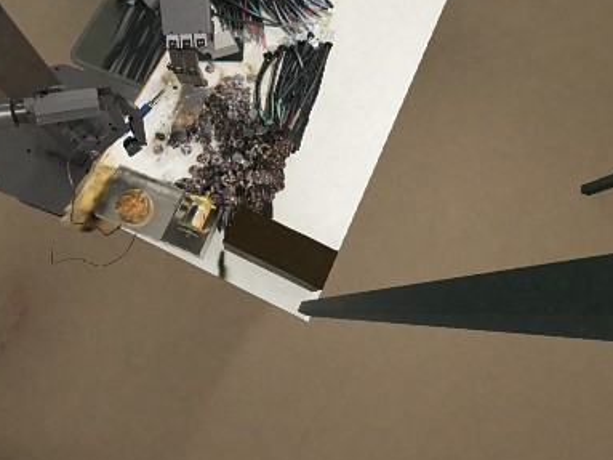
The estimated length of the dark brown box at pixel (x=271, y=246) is 0.219 m.
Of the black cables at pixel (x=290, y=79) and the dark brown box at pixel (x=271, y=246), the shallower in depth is the dark brown box.
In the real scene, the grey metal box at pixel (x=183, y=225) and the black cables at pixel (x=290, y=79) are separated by 0.462 m, point to point.
